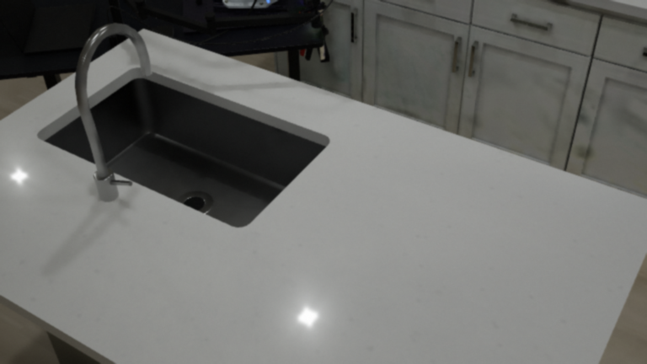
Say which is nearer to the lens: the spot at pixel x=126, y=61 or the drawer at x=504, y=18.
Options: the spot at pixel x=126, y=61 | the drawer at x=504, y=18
the spot at pixel x=126, y=61
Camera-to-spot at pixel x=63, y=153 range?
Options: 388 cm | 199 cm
199 cm
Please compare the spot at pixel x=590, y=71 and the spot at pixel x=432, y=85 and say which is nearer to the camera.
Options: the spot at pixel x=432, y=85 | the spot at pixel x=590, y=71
the spot at pixel x=590, y=71
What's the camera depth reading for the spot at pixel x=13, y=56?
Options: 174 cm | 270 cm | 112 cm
270 cm
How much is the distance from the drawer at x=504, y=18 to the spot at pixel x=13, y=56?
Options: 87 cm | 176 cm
176 cm
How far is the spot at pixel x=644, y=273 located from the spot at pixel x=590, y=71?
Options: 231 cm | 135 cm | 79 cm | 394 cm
79 cm
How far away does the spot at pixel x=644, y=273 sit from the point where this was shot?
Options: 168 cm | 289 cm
289 cm
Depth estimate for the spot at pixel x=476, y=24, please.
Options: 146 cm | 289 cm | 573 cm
289 cm
